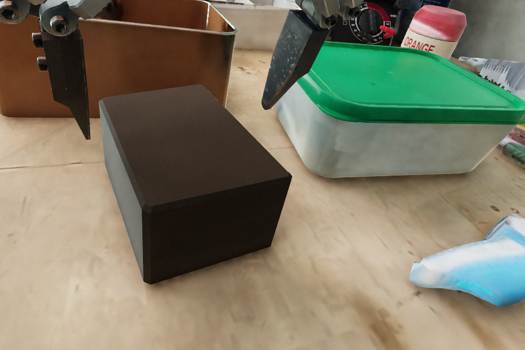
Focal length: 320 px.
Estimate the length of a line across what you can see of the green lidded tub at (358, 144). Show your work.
True span ~ 16.6 cm
Edges: (281, 123), (481, 161)
Apparent span = sqrt((481 - 281)**2 + (161 - 123)**2) = 204 px
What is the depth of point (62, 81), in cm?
11.8
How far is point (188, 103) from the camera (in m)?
0.21
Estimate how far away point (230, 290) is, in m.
0.17
